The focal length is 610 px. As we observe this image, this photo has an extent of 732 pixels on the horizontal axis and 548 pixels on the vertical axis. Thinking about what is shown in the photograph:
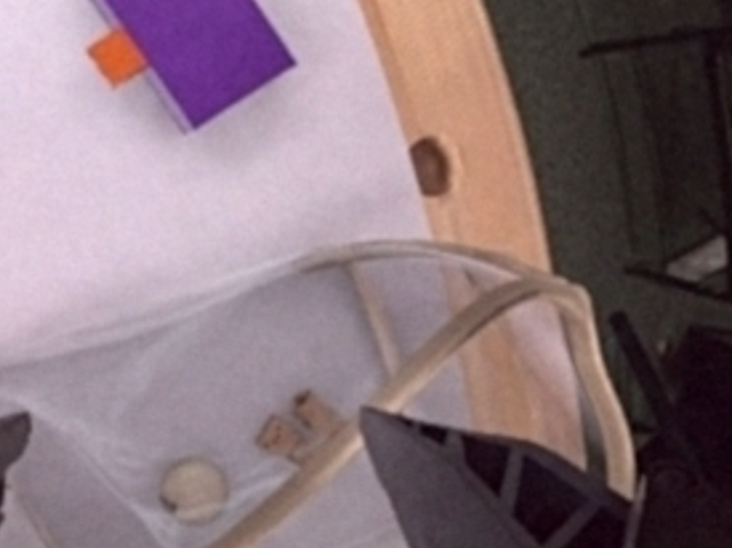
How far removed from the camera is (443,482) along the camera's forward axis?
3.27 inches

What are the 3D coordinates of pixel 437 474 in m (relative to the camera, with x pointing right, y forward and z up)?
(0.011, 0.085, -0.028)

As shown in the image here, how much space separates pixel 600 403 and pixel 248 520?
121 mm

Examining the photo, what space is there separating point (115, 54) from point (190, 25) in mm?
36

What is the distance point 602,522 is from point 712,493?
0.050ft

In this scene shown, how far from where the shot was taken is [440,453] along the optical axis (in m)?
0.09

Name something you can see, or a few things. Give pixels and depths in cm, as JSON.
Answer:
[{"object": "purple box", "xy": [206, 6], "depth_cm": 25.2}]

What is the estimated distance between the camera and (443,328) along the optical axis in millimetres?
168

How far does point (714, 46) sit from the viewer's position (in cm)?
67.1

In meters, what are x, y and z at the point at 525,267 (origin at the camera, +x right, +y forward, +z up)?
(0.054, 0.202, 0.003)

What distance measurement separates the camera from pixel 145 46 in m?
0.24

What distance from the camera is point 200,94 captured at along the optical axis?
0.26 metres

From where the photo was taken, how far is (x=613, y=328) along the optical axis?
121.4 centimetres

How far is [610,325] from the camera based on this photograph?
1.22 m
